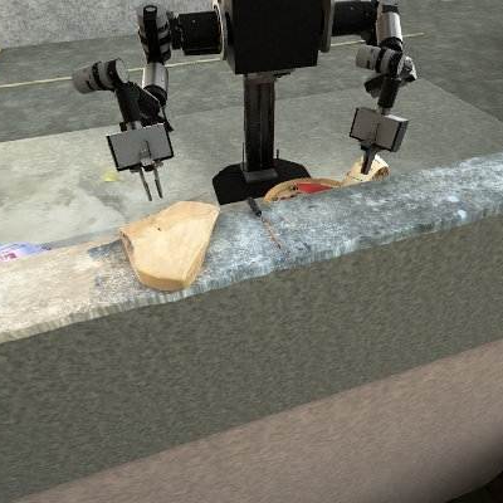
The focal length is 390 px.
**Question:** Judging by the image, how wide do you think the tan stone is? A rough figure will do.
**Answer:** 22 cm

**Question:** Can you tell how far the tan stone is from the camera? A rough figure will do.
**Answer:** 95 cm

